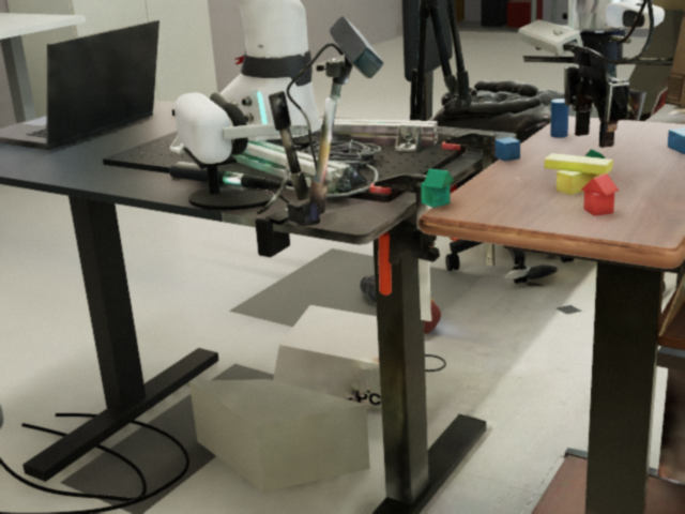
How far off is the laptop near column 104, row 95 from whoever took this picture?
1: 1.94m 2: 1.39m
1

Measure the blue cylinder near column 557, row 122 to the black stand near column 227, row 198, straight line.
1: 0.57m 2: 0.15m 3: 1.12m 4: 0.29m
1

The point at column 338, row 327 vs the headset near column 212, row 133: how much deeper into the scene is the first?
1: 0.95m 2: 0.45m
1

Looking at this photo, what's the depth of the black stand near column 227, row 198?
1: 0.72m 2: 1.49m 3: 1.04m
2

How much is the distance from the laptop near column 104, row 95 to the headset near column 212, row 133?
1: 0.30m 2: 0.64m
2

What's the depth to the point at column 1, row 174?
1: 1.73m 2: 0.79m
1

